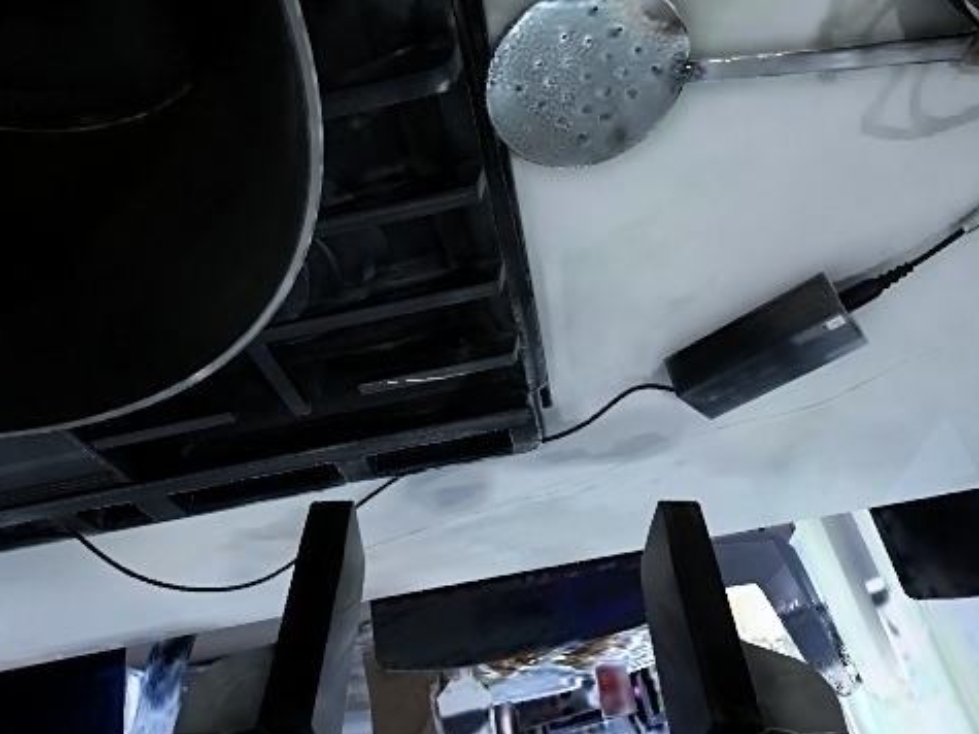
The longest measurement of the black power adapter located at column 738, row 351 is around 109 mm.
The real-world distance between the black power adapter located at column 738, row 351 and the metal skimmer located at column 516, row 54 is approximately 246 mm.
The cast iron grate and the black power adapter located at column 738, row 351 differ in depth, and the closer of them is the cast iron grate.
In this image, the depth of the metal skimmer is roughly 285 mm.
